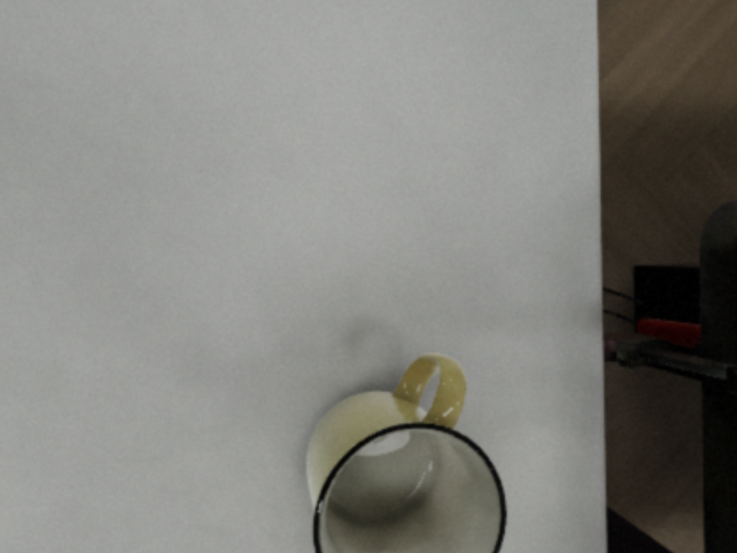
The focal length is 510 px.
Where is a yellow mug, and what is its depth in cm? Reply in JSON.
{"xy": [411, 465], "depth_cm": 32.2}
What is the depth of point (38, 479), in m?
0.30
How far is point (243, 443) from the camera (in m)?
0.32
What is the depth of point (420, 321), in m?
0.33
